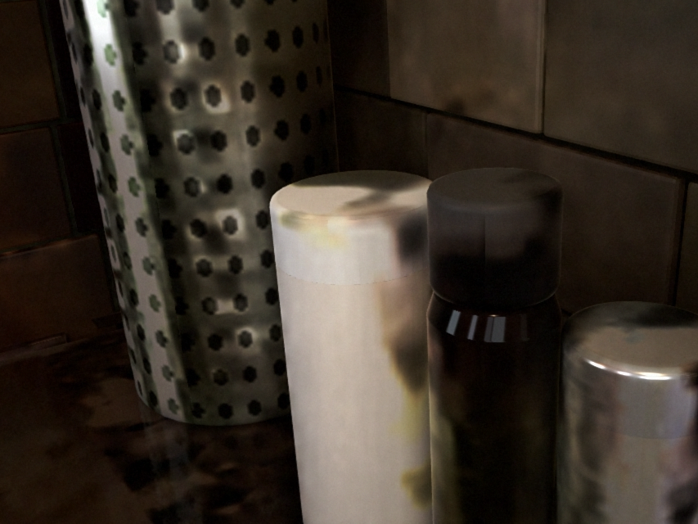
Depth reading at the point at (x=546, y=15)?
Roughly 19.9 centimeters from the viewpoint.
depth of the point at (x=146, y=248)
Around 23.5 centimeters.
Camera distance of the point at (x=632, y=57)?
Looks like 17.5 centimeters.
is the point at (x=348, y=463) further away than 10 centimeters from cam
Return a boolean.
true
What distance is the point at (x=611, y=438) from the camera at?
It's roughly 13.3 centimeters from the lens.
